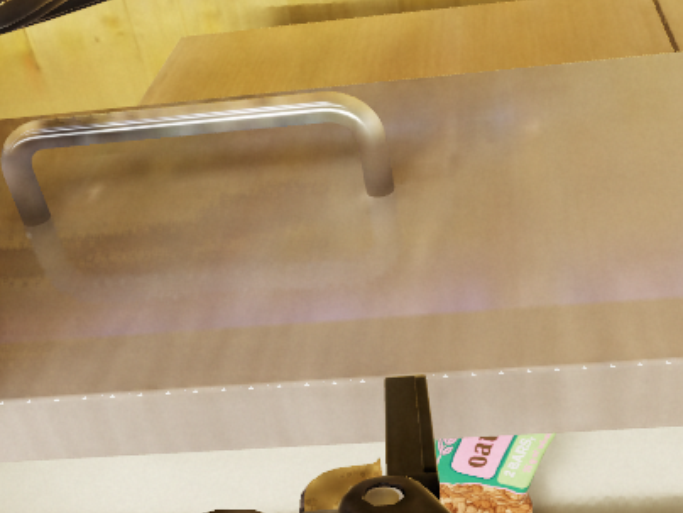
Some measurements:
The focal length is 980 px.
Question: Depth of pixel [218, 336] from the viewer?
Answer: 0.228 m.

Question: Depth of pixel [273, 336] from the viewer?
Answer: 0.225 m.

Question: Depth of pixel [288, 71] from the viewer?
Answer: 0.821 m.

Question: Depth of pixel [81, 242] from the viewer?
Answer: 0.275 m.

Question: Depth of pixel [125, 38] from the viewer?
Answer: 1.060 m.

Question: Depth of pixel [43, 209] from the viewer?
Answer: 0.287 m.

